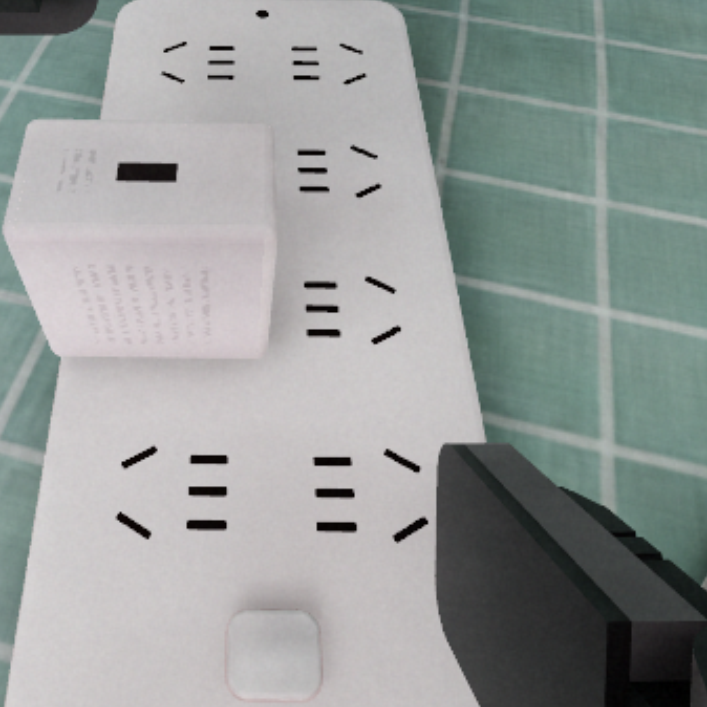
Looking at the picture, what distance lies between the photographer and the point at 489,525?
0.247 feet

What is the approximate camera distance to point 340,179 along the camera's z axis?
0.630ft

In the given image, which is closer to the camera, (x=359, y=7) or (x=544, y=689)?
(x=544, y=689)

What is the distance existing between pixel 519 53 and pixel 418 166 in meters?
0.10

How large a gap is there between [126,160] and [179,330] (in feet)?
0.12

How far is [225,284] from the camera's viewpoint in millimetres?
135

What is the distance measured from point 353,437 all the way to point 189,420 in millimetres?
34

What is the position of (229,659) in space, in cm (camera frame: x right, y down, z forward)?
(-2.2, 5.2, 13.6)

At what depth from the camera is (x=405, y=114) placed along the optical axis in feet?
0.68

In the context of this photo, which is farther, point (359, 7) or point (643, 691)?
point (359, 7)

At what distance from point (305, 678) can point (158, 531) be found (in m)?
0.04

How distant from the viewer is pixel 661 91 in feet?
0.86

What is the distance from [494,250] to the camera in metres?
0.22

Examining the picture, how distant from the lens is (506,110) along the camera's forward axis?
0.25 m

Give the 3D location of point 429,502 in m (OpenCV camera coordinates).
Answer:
(0.014, 0.028, 0.157)

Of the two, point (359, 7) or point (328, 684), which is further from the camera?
point (359, 7)

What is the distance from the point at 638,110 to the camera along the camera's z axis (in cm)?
25.6

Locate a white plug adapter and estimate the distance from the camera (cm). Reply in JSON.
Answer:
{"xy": [204, 254], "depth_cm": 12.6}
